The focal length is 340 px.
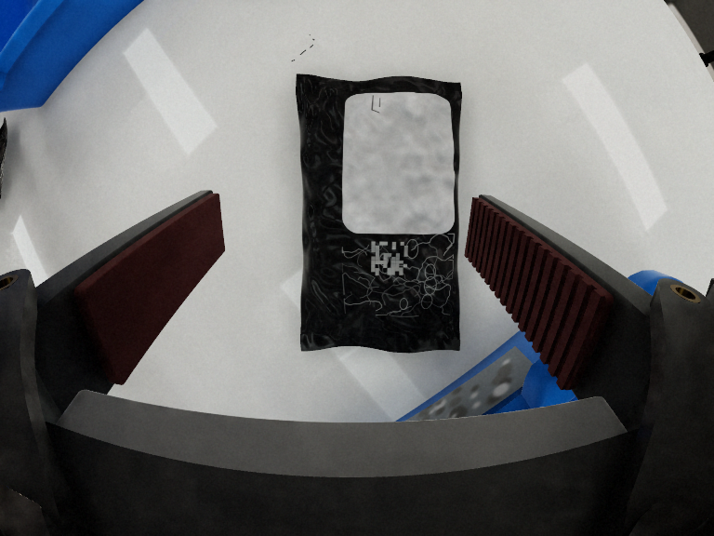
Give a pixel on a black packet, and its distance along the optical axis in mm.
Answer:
(392, 295), 152 mm

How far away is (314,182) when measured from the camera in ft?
0.483

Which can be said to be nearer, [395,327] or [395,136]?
[395,136]

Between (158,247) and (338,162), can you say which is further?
(338,162)

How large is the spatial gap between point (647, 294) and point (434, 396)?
154 mm

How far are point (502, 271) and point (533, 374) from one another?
4.2 cm

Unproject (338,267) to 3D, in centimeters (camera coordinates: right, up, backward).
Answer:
(-0.8, 0.0, -14.9)

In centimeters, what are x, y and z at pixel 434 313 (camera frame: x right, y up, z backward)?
(3.7, -2.2, -16.0)

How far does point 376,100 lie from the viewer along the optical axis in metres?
0.148

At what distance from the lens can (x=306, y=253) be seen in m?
0.156

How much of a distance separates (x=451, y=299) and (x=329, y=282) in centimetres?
5.7

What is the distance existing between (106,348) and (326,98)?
0.144 metres

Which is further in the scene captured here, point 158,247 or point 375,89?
point 375,89

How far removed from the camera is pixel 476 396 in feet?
0.460

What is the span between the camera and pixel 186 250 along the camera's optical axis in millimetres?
83

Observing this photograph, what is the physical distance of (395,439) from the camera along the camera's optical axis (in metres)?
0.023

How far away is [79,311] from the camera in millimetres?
44

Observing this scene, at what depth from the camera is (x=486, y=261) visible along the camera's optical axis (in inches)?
3.82
